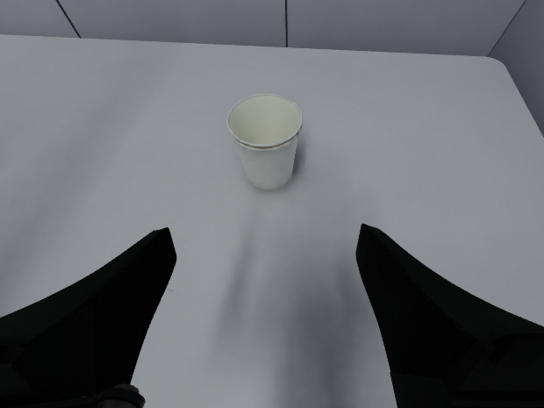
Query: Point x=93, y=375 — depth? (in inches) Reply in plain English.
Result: Seen from the camera, point x=93, y=375 lies at a depth of 3.0 inches.
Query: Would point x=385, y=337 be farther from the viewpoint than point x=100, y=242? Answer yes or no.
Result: No.
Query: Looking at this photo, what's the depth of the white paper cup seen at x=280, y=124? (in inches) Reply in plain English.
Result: The depth of the white paper cup seen at x=280, y=124 is 11.4 inches.
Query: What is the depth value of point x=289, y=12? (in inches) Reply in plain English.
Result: From where the picture was taken, point x=289, y=12 is about 18.6 inches away.
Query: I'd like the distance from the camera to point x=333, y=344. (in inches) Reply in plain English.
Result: Measured from the camera, point x=333, y=344 is 8.8 inches away.
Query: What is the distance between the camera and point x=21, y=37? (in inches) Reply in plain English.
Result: Relative to the camera, point x=21, y=37 sits at a depth of 20.8 inches.
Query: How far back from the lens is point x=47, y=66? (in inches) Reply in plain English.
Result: The distance from the camera to point x=47, y=66 comes out to 18.5 inches.
